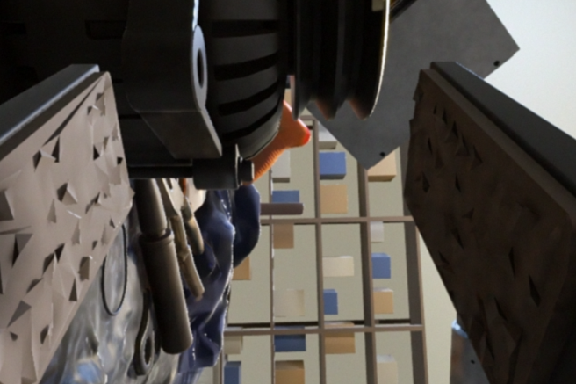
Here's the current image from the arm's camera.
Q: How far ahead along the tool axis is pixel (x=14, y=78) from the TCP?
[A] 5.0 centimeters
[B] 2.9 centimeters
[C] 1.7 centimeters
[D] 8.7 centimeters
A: [D] 8.7 centimeters
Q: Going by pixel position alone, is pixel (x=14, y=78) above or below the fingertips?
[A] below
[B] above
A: [B] above
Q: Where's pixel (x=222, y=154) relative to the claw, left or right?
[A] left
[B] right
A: [A] left
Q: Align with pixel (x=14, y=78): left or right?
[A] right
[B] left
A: [B] left
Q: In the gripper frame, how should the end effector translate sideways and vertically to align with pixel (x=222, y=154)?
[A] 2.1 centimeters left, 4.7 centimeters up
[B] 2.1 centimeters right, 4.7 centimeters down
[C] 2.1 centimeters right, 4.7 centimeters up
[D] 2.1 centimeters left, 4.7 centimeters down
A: [D] 2.1 centimeters left, 4.7 centimeters down
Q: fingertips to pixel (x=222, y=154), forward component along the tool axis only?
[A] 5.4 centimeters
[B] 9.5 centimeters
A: [B] 9.5 centimeters
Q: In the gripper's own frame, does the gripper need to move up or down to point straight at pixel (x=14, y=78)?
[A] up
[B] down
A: [B] down
